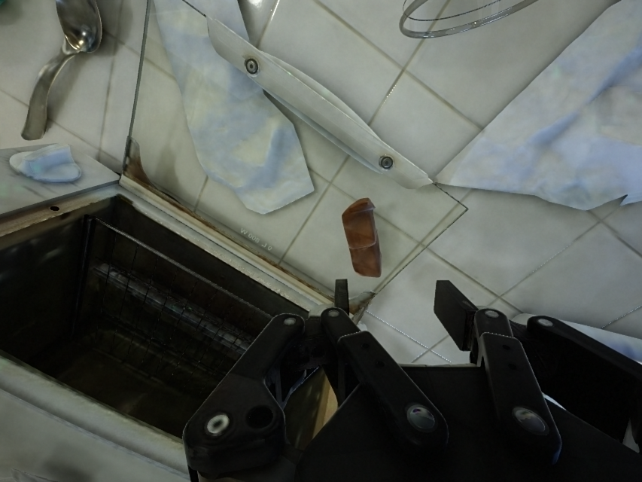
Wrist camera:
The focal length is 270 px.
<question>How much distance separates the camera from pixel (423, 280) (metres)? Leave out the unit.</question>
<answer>0.294</answer>
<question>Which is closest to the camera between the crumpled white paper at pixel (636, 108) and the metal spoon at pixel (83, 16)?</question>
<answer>crumpled white paper</answer>
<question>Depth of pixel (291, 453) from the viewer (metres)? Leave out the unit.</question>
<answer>0.069</answer>
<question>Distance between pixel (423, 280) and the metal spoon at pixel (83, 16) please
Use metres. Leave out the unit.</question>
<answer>0.395</answer>
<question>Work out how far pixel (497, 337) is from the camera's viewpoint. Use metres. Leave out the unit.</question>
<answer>0.089</answer>
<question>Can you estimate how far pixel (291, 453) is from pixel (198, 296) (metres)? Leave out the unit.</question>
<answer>0.286</answer>
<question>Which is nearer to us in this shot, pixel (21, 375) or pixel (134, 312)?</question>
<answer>pixel (21, 375)</answer>
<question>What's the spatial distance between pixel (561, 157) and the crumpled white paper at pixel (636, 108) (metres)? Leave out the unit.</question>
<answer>0.049</answer>
